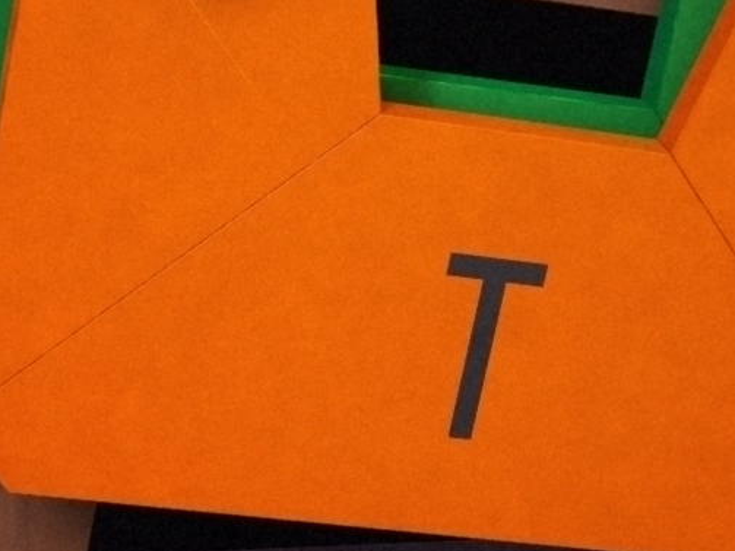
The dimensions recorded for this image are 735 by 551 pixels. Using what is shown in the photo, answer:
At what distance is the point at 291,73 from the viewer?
38.4 centimetres

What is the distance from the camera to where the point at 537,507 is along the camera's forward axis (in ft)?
1.365

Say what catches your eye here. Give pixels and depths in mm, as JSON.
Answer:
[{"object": "orange plate", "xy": [328, 316], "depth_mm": 398}]

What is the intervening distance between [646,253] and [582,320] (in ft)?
0.045

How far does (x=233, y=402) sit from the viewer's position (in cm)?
40.0

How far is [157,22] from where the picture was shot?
37.8 centimetres

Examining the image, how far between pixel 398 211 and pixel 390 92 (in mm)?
28

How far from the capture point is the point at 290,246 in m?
0.393

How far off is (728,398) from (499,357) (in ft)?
0.122

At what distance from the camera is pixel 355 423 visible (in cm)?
40.5

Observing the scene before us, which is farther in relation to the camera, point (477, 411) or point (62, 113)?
point (477, 411)

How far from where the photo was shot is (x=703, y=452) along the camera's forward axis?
0.419 meters

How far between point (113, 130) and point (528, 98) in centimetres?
7.3

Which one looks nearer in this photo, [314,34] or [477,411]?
[314,34]

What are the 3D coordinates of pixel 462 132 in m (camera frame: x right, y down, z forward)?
(0.014, -0.020, 0.392)

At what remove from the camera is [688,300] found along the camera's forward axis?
0.409 metres

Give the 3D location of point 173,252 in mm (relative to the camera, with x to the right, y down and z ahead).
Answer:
(-28, -3, 390)
